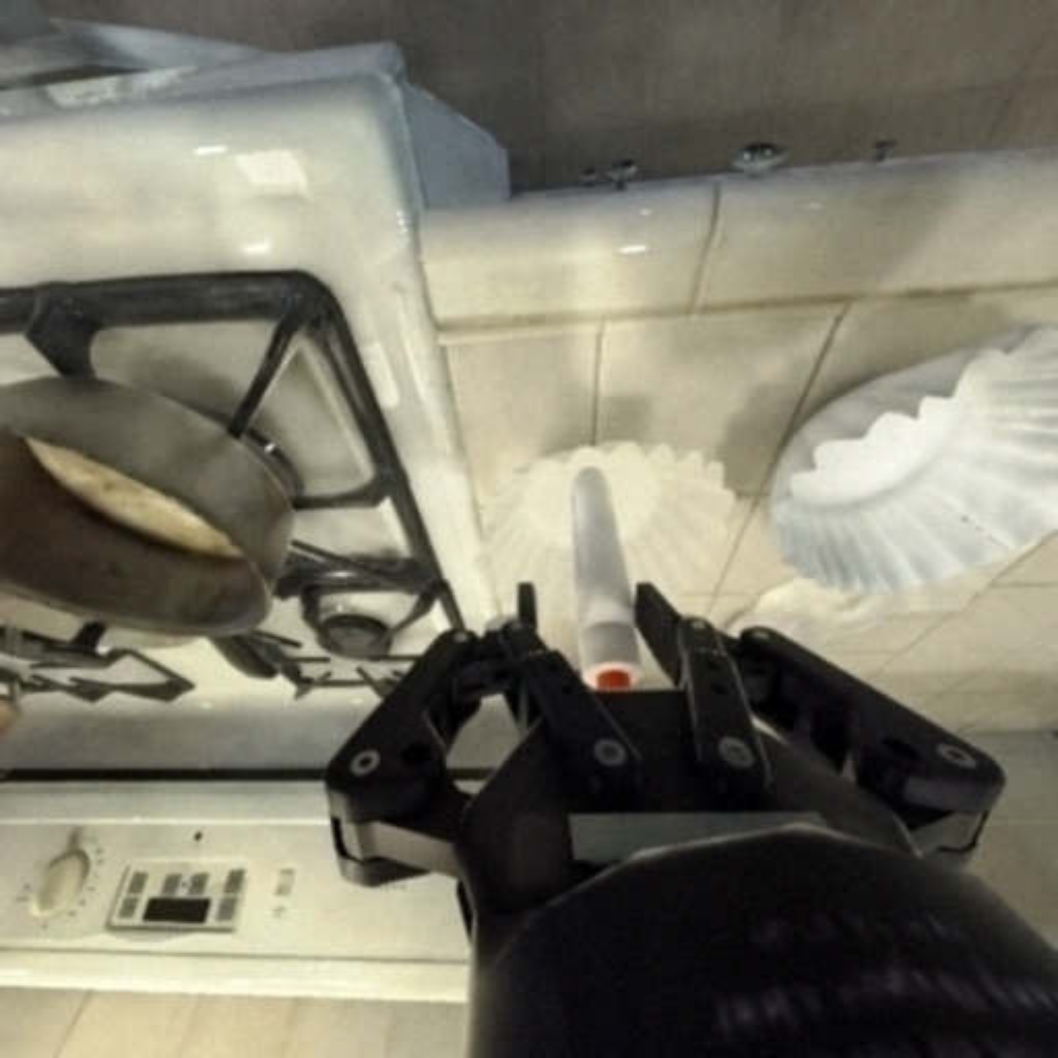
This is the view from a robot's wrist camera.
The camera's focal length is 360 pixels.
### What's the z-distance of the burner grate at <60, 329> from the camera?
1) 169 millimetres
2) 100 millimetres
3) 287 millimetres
1

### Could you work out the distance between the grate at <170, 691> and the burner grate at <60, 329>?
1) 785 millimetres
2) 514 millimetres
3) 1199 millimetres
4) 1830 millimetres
2

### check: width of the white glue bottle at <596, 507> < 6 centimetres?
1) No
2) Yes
2

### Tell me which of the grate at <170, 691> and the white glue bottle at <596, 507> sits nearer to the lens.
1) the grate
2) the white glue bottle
2

